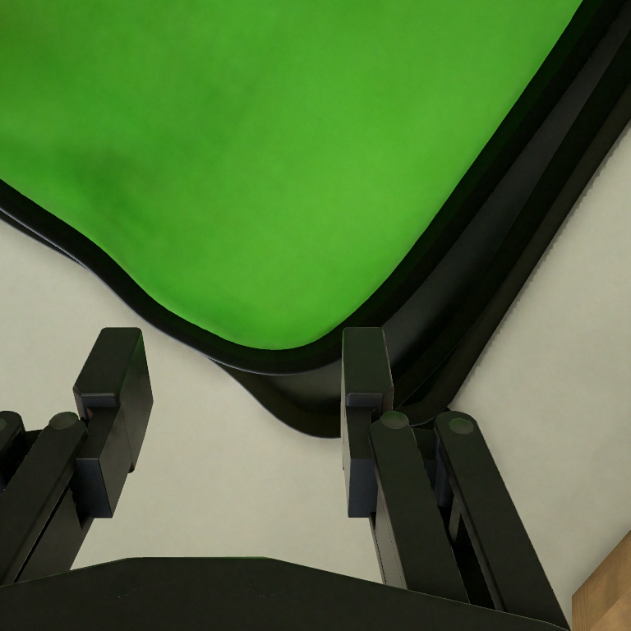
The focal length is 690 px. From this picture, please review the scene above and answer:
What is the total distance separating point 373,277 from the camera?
202mm

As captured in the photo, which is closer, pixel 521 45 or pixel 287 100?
pixel 521 45

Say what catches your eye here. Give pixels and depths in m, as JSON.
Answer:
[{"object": "wooden tray wall", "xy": [582, 620], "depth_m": 0.191}]

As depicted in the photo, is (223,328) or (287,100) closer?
(287,100)

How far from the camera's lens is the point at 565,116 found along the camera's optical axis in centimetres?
17.7

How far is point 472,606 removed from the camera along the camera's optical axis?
7.4 centimetres

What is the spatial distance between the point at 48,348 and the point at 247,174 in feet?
0.358

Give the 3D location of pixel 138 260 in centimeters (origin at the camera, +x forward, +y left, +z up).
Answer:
(22.7, 5.9, 1.8)

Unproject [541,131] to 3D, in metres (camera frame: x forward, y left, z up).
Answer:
(0.180, -0.059, 0.048)

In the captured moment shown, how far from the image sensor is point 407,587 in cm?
8.2

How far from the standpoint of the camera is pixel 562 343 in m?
0.195

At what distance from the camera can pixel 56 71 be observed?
8.70 inches

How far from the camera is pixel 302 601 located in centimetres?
7.5

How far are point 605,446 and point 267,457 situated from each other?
0.107m

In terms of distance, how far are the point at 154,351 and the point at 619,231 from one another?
0.154 meters

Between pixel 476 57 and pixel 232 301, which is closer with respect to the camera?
pixel 476 57

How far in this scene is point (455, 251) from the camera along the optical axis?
194 mm

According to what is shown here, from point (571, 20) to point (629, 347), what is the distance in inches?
3.43
